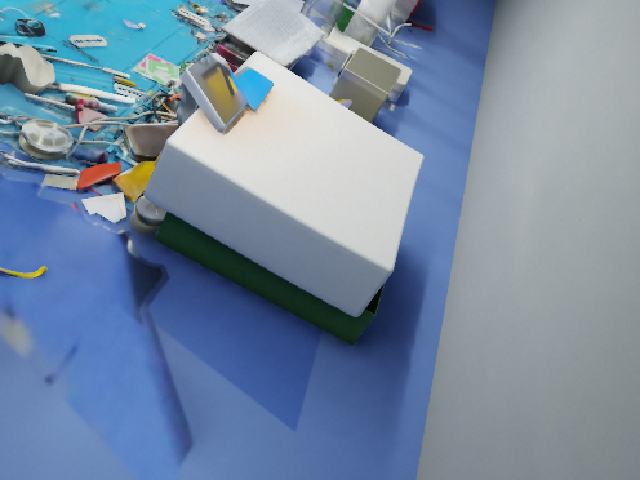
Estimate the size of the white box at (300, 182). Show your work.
Physical size ~ 22.0 cm
Opposite edges: (189, 117), (399, 240)
Size in the image = sqrt((399 - 189)**2 + (240 - 117)**2) = 243 px
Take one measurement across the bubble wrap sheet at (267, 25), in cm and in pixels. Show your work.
Physical size ~ 9.8 cm
Opposite edges: (244, 10), (307, 52)
Size in the image = sqrt((307 - 244)**2 + (52 - 10)**2) = 76 px
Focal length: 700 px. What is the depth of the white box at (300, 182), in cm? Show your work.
Distance from the camera = focal length * physical size / size in the image = 700 * 22.0 / 243 = 63.4 cm
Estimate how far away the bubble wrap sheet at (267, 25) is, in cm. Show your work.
Distance from the camera = focal length * physical size / size in the image = 700 * 9.8 / 76 = 90.3 cm
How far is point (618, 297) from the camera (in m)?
0.457
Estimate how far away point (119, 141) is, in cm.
72.1
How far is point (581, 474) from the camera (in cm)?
39.3
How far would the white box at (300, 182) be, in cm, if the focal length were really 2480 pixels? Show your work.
Distance from the camera = focal length * physical size / size in the image = 2480 * 22.0 / 243 = 224.5 cm
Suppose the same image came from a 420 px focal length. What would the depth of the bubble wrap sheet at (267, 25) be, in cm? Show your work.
Distance from the camera = focal length * physical size / size in the image = 420 * 9.8 / 76 = 54.2 cm
